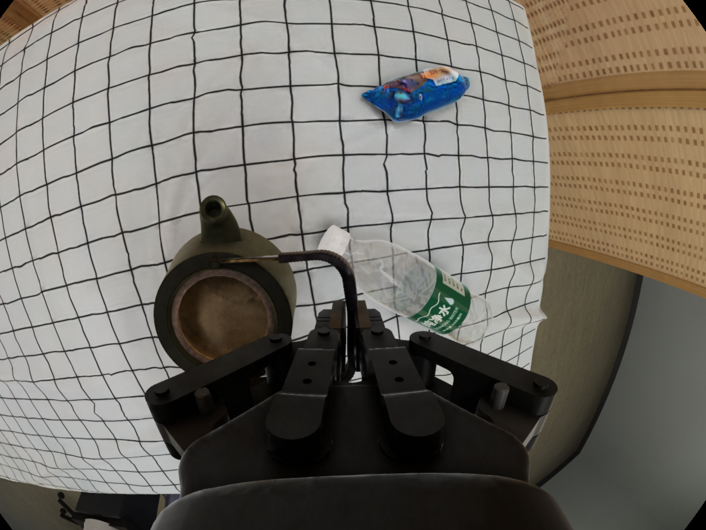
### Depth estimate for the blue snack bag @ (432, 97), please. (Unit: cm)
24.9

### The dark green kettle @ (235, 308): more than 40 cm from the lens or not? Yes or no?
no

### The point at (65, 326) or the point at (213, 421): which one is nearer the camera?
point at (213, 421)

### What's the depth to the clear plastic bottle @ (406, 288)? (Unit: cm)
26.4

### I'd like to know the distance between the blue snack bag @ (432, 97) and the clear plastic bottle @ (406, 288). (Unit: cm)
18.8

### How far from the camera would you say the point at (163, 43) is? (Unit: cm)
18.8

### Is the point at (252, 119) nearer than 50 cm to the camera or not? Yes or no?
yes

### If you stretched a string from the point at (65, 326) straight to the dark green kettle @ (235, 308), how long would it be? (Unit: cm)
25.1

